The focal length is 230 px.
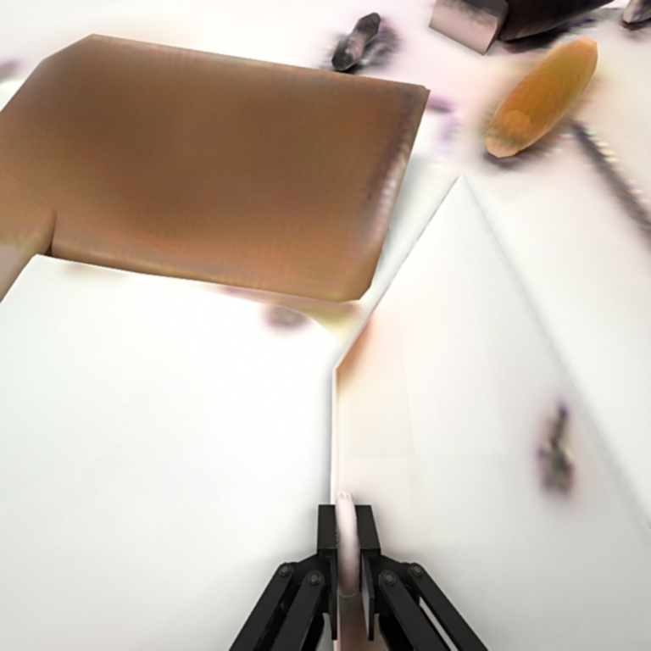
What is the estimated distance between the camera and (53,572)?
103 mm

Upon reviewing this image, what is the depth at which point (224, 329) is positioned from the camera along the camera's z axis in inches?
5.63

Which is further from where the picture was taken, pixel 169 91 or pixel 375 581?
pixel 169 91

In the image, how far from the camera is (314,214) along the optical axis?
0.504 feet

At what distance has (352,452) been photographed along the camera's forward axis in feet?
0.38

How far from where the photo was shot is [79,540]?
0.11 metres

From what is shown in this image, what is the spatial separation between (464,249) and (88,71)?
0.29 metres

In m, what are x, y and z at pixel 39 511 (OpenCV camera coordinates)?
(-0.136, 0.089, 0.109)

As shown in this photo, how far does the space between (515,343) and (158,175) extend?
0.26 meters

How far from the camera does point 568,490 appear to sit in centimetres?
11.7

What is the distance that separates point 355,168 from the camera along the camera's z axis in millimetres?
151

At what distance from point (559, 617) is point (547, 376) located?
108 millimetres

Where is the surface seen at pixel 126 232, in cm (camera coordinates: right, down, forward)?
(-13.8, -6.4, 15.9)

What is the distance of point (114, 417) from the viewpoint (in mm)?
124

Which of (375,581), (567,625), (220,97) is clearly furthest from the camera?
(220,97)

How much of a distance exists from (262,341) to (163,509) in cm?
9.5

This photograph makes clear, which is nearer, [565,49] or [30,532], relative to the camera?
[30,532]
